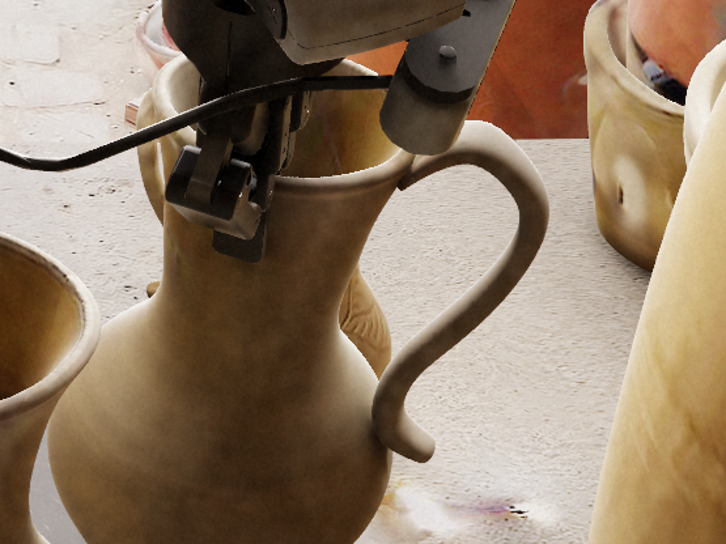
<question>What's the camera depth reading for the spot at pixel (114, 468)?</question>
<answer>3.1 feet</answer>
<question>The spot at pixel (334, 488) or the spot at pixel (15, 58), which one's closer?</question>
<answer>The spot at pixel (334, 488)</answer>
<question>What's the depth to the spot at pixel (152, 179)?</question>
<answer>4.9 feet</answer>
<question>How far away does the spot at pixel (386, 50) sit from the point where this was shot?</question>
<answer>7.4 feet</answer>
